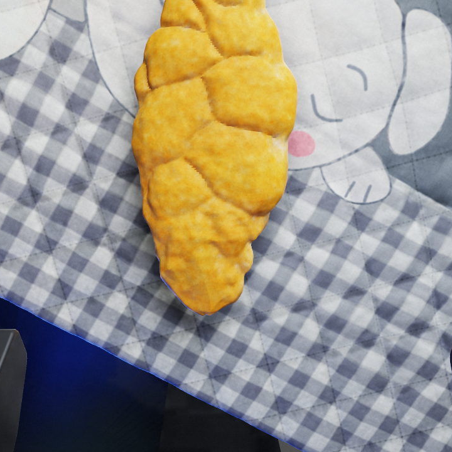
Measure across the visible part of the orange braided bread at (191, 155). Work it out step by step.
Real size ≈ 7.7 cm
Edge pixels: (133, 153), (288, 160)
Size in the image = √((288 - 133)² + (160 - 153)²) = 155 px
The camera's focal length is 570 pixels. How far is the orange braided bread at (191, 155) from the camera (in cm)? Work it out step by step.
Depth = focal length × real size / size in the image = 570 × 7.7 / 155 = 28.3 cm
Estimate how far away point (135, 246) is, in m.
0.326
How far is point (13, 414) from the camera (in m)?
0.109
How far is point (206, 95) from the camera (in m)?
0.279
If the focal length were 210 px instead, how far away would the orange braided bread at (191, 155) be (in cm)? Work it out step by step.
Depth = focal length × real size / size in the image = 210 × 7.7 / 155 = 10.4 cm
